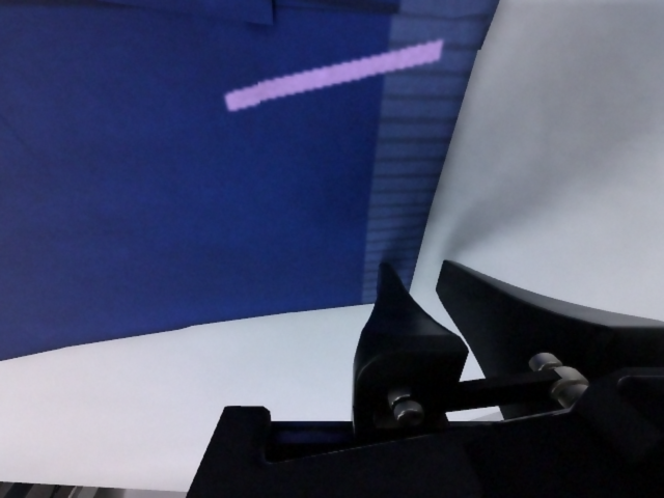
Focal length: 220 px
**Question:** Is point (8, 274) at less than 24cm from the camera?
**Answer:** yes

**Question:** Point (198, 311) is how far from the camera (centimeters)? Tell me briefly.
**Answer:** Measured from the camera, point (198, 311) is 13.0cm away.

**Question:** Can you tell me whether point (464, 475) or point (506, 24) is closer to the camera? Tell me briefly.
**Answer:** In the comparison between point (464, 475) and point (506, 24), the closer to the camera is point (464, 475).

**Question:** Which is nearer to the camera, would you say: point (369, 247) or point (89, 15)? Tell me briefly.
**Answer:** The nearer to the camera, of point (369, 247) and point (89, 15), is point (89, 15).

**Question:** What's the depth to point (99, 144) (centimeters)? Tell me briefly.
**Answer:** Point (99, 144) sits 7.6cm from the camera.

